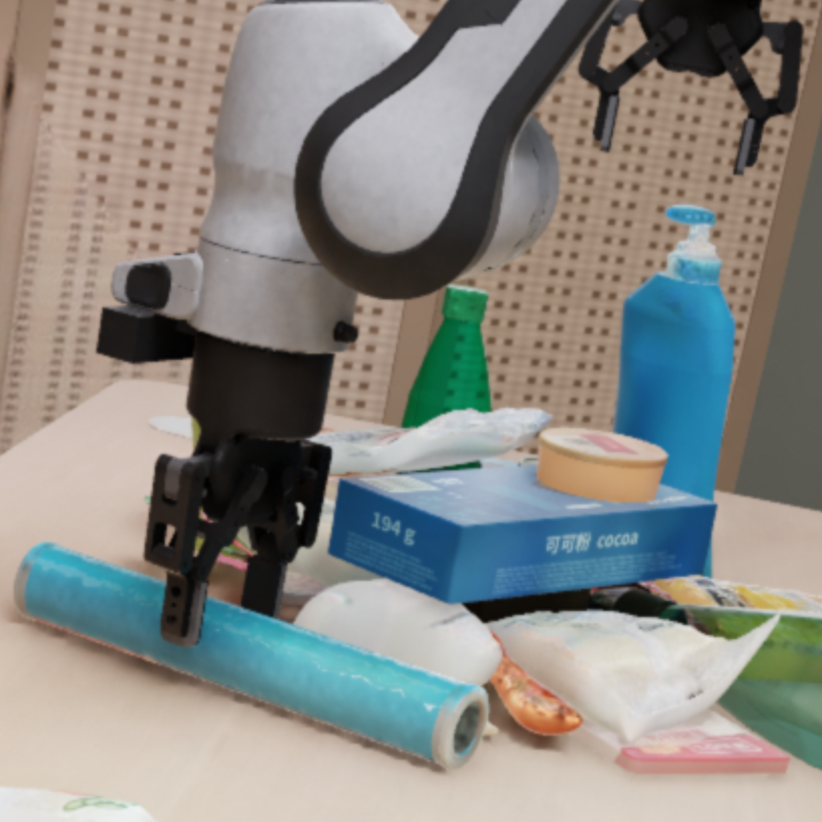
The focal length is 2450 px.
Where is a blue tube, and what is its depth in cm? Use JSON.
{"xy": [290, 676], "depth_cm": 131.8}
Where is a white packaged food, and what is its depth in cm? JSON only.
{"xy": [640, 660], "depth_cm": 140.0}
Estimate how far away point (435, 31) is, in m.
1.133
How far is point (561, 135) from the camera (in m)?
2.484
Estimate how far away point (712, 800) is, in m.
1.322
